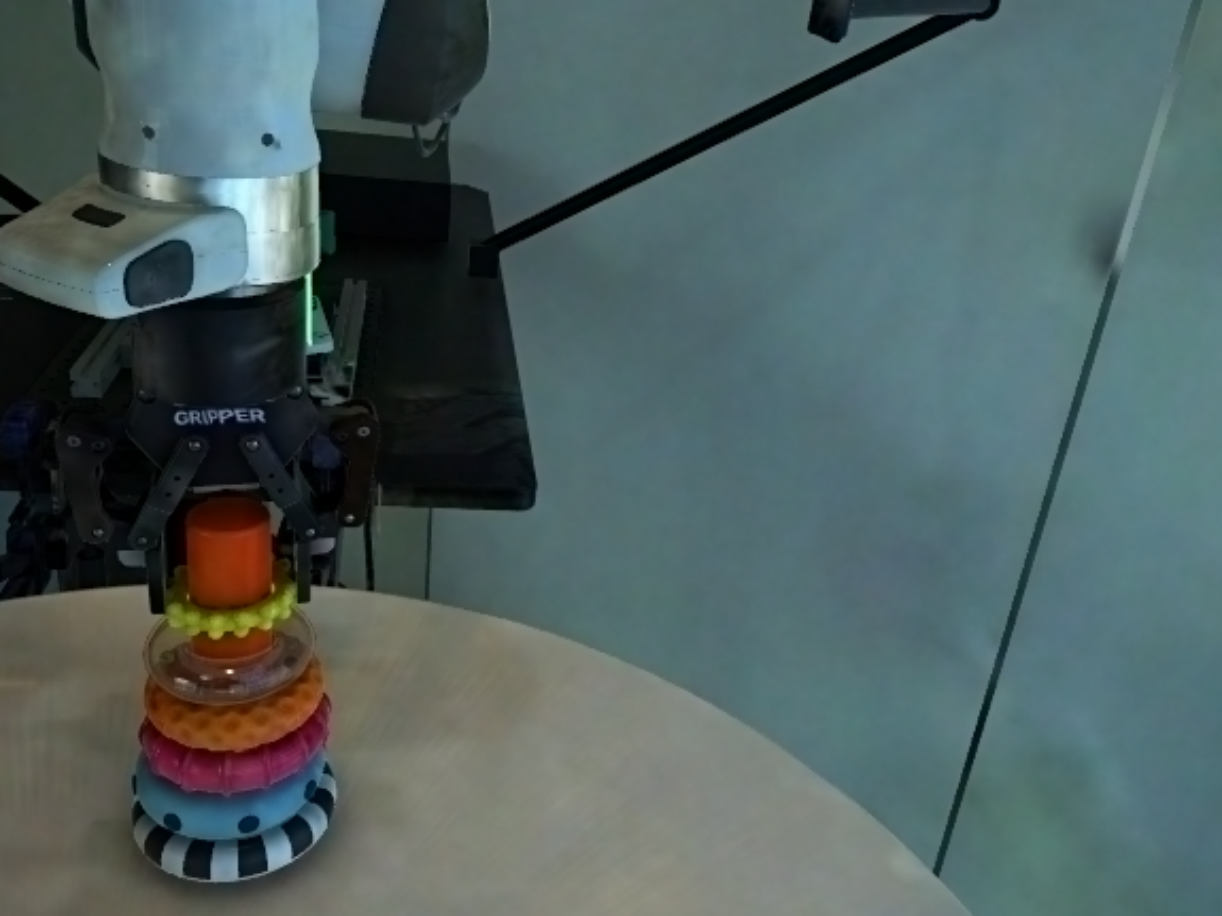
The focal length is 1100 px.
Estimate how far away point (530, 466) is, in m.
1.010
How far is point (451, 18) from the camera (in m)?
0.507
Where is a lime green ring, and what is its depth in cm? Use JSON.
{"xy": [283, 583], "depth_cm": 55.9}
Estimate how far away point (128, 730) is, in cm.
66.8
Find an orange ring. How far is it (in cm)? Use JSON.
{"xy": [228, 721], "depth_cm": 53.7}
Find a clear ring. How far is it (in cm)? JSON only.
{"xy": [179, 662], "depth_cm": 53.5}
